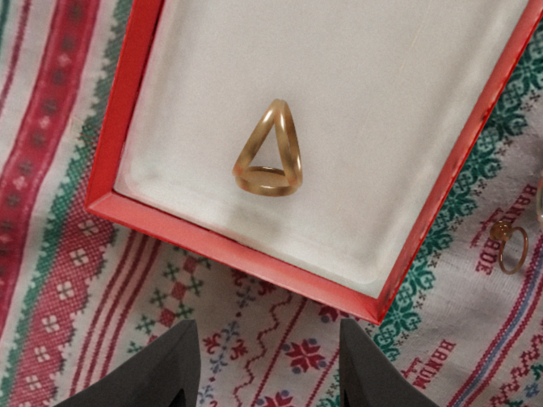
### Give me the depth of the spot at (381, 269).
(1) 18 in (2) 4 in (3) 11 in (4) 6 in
(4) 6 in

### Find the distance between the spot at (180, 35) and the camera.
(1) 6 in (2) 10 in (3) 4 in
(1) 6 in

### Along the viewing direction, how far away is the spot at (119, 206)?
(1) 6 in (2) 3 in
(1) 6 in

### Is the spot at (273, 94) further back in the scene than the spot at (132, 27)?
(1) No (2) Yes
(2) Yes

